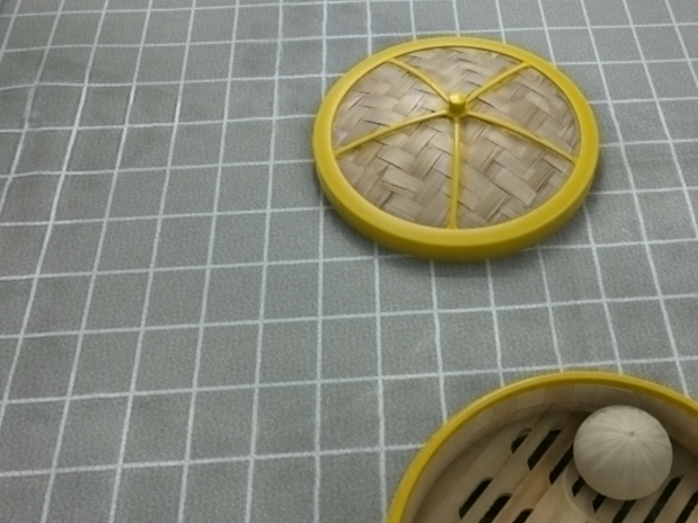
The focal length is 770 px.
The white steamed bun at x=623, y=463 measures 5.2 cm across.
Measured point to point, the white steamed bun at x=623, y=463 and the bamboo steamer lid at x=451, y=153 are 25.7 cm apart.
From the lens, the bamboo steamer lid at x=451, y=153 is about 55.5 cm away.
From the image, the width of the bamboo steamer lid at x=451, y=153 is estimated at 21.4 cm.
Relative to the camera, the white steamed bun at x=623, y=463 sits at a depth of 40.5 cm.
